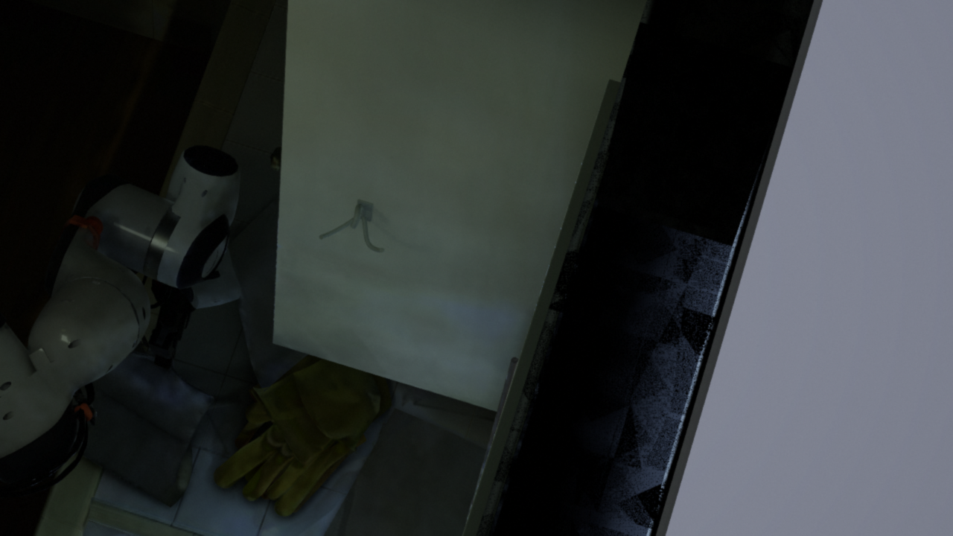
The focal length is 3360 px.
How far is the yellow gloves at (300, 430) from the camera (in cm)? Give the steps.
Actual span ≈ 14.9 cm
Edge pixels: (248, 406), (349, 454)
Span in pixels = sqrt((349 - 248)^2 + (454 - 406)^2) = 112 px
Depth = focal length * actual span / span in pixels = 3360 * 14.9 / 112 = 447.0 cm
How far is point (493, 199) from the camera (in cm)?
353.0
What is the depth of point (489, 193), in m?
3.519
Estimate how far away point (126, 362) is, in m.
4.347
